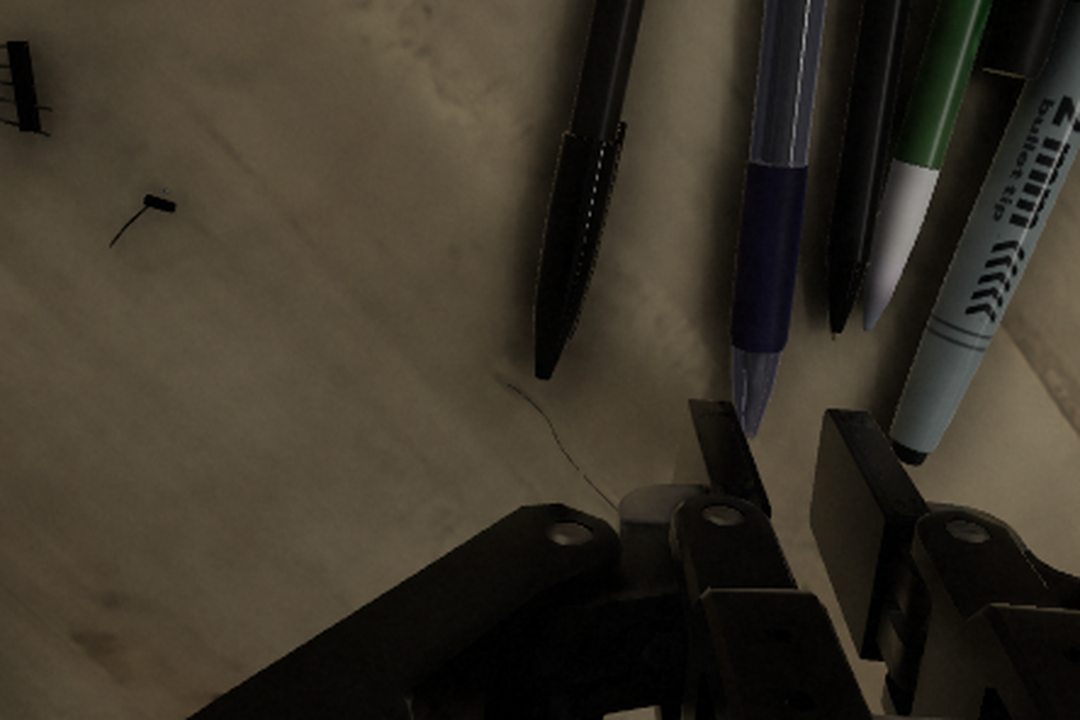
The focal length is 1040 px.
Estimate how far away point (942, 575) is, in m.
0.115
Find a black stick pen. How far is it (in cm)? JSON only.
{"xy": [842, 263], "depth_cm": 18.7}
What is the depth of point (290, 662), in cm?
9.0
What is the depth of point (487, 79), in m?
0.183
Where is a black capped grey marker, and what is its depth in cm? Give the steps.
Location: (979, 293)
Endpoints: (968, 219), (1033, 247)
Apparent span = √((1033 − 968)² + (247 − 219)²) = 71 px
Actual span ≈ 1.2 cm
Depth = focal length × actual span ÷ apparent span = 1040 × 1.2 ÷ 71 = 17.6 cm
